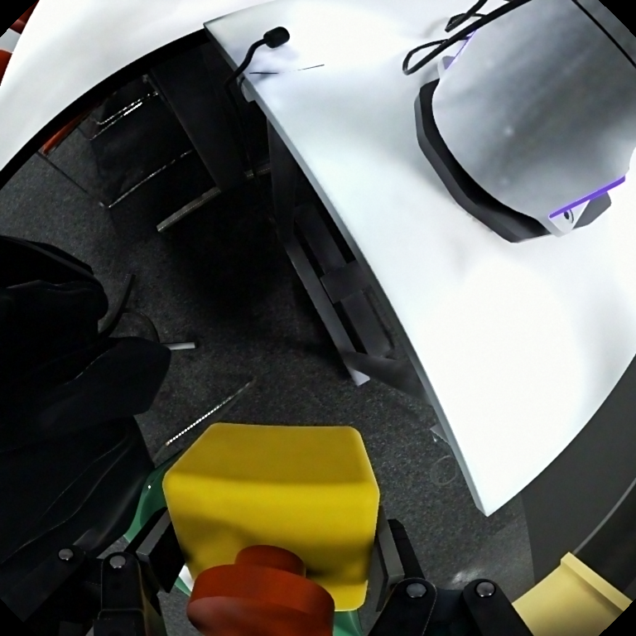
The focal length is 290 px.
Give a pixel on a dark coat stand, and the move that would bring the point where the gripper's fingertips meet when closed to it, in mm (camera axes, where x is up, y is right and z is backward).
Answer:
(109, 324), offset (63, -627, -642)

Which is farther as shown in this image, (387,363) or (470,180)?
(387,363)

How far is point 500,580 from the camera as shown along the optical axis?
3.142ft

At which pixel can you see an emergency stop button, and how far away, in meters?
(260,511), 0.071 meters

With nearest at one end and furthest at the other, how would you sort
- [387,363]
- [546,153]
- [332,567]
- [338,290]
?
[332,567], [546,153], [387,363], [338,290]

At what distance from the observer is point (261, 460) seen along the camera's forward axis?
8.9 centimetres

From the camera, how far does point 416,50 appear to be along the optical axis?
0.615 feet

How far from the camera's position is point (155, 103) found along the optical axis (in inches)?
36.90

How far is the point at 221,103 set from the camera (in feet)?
3.13

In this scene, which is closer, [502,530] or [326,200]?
[326,200]

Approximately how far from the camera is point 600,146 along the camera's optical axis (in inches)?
3.40

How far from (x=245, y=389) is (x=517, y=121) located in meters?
0.80

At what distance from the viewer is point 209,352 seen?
925 millimetres

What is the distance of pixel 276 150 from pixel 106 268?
0.91 meters

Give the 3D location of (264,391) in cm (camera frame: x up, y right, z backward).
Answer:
(-24.1, -17.6, -93.1)

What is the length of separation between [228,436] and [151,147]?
129.4 cm

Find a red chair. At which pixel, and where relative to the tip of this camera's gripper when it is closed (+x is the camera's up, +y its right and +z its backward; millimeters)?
(71, 126), offset (623, -678, -382)

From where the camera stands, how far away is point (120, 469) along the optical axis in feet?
1.19

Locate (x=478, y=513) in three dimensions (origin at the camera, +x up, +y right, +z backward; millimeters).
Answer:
(-867, 713, -959)
